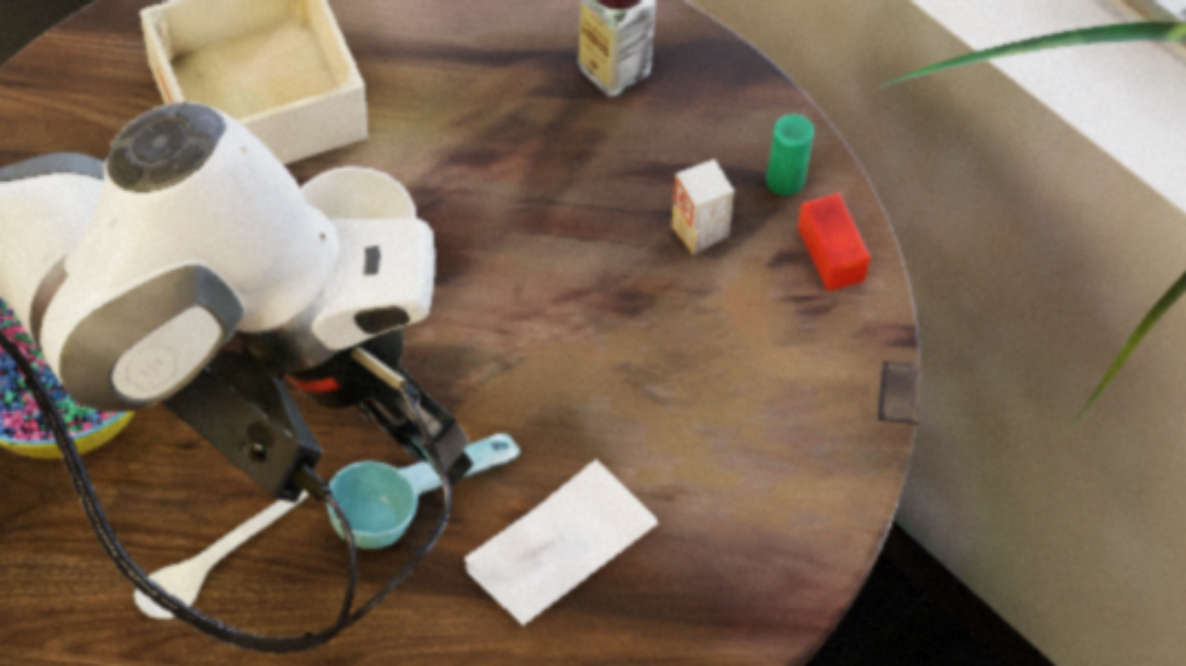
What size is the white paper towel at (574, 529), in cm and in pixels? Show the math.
True span ≈ 12.3 cm
Endpoints: (491, 593), (628, 490)
Span in pixels = √((628 - 491)² + (593 - 490)²) = 171 px
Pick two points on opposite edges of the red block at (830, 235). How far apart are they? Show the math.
True span ≈ 6.6 cm
Endpoints: (814, 201), (853, 284)
Span in pixels = √((853 - 814)² + (284 - 201)²) = 92 px
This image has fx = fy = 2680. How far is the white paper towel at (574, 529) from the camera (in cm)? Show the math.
Depth = focal length · true span / span in pixels = 2680 · 12.3 / 171 = 192.8 cm
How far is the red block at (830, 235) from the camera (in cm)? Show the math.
Depth = focal length · true span / span in pixels = 2680 · 6.6 / 92 = 192.3 cm
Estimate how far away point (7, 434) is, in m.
1.849
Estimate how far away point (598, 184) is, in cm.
196.8
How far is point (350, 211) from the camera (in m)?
1.883
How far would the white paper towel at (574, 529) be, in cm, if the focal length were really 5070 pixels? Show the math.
Depth = focal length · true span / span in pixels = 5070 · 12.3 / 171 = 364.7 cm
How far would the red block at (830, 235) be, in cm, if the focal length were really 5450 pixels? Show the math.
Depth = focal length · true span / span in pixels = 5450 · 6.6 / 92 = 391.0 cm
